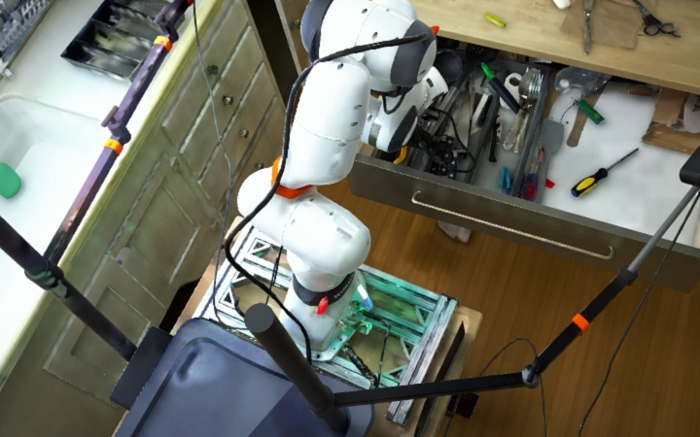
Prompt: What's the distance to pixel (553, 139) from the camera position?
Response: 178 centimeters

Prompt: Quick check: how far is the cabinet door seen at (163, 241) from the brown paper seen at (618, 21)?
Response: 129 centimeters

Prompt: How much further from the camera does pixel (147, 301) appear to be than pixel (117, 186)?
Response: 32 centimeters

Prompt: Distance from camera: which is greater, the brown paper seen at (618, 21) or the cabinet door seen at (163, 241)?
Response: The cabinet door

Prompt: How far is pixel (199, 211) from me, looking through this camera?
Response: 218 centimeters

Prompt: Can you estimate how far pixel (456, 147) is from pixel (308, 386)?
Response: 93 centimeters

